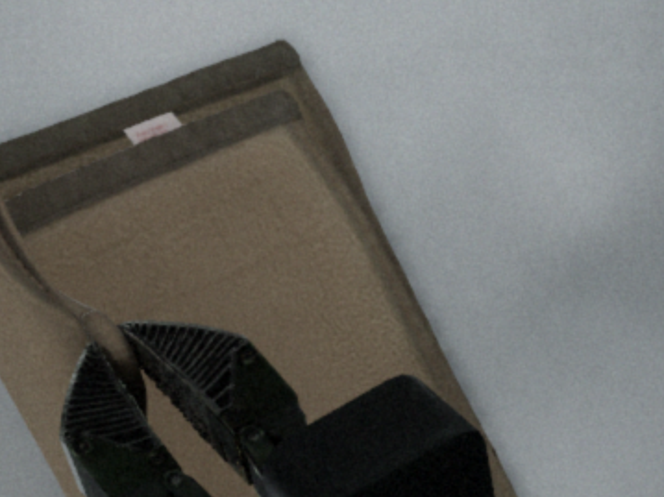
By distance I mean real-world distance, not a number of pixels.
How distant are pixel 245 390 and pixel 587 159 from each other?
0.343 m

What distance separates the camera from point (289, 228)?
2.961 ft

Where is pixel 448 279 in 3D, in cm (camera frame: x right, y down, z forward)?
(5.3, 1.4, 91.9)

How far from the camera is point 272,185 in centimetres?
90.8

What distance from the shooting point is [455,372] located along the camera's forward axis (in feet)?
2.972

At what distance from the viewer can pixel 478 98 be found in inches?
37.41

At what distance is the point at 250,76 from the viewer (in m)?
0.930

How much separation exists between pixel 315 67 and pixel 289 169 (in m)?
0.059

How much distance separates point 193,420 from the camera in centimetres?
67.6

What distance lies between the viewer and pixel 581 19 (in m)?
0.971

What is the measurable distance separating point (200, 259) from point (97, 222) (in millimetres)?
49

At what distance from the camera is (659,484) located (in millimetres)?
904

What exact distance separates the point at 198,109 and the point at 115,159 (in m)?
0.049

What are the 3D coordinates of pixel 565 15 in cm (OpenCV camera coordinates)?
(11.1, -11.2, 97.1)

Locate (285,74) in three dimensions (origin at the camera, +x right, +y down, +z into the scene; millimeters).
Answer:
(-22, -81, 934)

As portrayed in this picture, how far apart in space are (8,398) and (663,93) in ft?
1.124

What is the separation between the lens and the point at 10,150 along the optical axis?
0.900 metres
